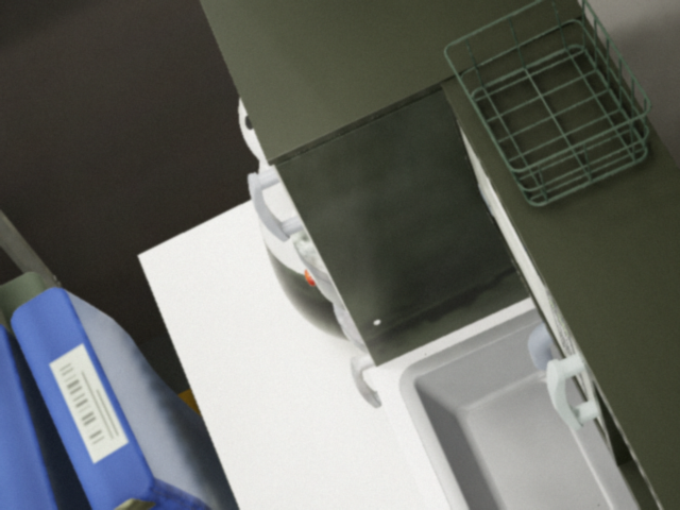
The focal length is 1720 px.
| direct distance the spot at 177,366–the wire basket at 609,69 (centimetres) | 221 |
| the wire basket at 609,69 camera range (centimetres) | 132 |
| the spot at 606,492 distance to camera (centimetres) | 163 |
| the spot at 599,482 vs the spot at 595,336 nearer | spot at 595,336 |
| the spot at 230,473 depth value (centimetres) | 228 |
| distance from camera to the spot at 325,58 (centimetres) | 143 |
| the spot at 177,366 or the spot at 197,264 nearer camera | spot at 197,264 |
